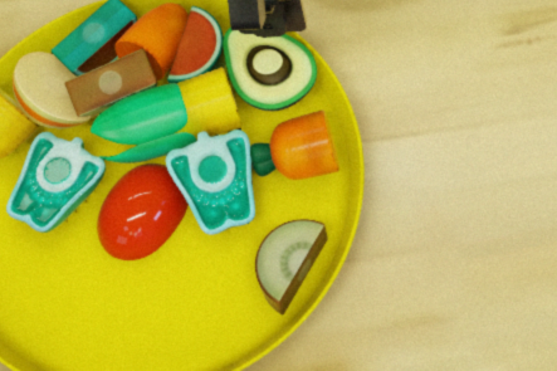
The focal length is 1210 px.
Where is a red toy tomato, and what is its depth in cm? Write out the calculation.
Location: (123, 234)
Edge pixels: (113, 186), (167, 240)
Apparent size = √((167 − 113)² + (240 − 186)²) = 76 px
Physical size ≈ 4.3 cm
Distance = focal length × physical size / apparent size = 1210 × 4.3 / 76 = 68.5 cm
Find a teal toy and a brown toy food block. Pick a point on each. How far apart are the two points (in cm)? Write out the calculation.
Teal toy: pixel (211, 174), depth ≈ 67.7 cm
Brown toy food block: pixel (91, 99), depth ≈ 69.7 cm
Gap in the image plane ≈ 8.2 cm
Depth gap = 69.7 − 67.7 = 2.0 cm
Straight-line distance = √(gap in the image plane² + depth gap²) = √(8.2² + 2.0²) = 8.4 cm
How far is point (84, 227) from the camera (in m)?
0.694
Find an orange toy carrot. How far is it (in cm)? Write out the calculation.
Location: (299, 151)
Edge pixels: (251, 160), (334, 139)
Apparent size = √((334 − 251)² + (160 − 139)²) = 86 px
Physical size ≈ 4.8 cm
Distance = focal length × physical size / apparent size = 1210 × 4.8 / 86 = 67.5 cm
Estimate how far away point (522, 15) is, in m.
0.731
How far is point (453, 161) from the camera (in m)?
0.691
